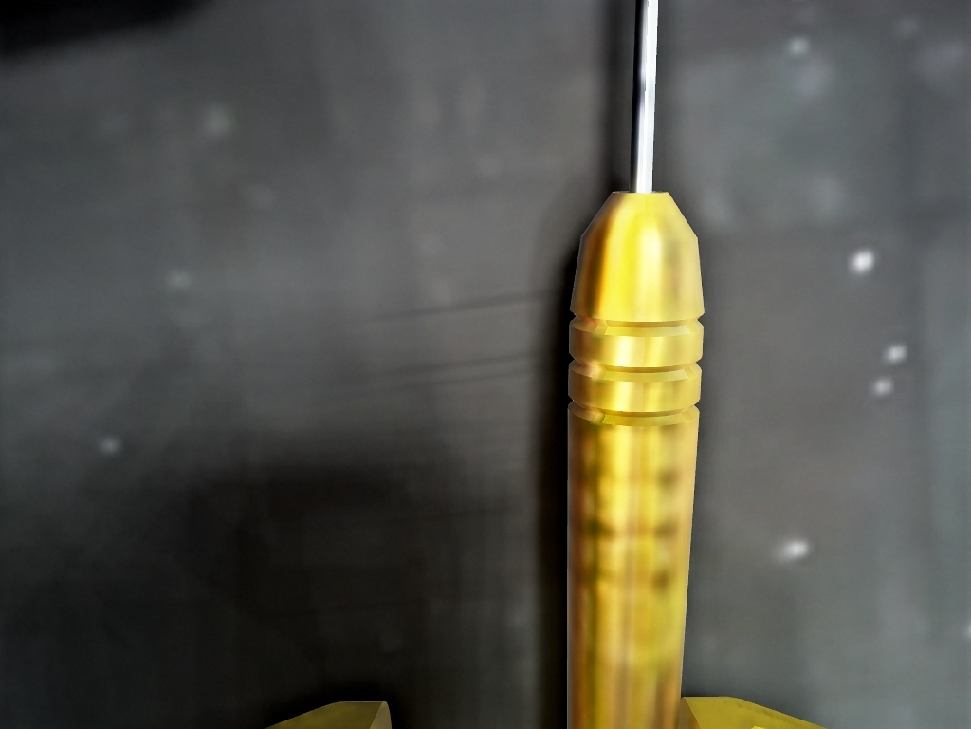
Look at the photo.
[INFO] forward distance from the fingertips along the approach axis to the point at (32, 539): 0.5 cm
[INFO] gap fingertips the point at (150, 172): 6.3 cm
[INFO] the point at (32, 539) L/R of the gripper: left
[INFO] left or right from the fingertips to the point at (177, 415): left
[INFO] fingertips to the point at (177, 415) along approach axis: 0.8 cm
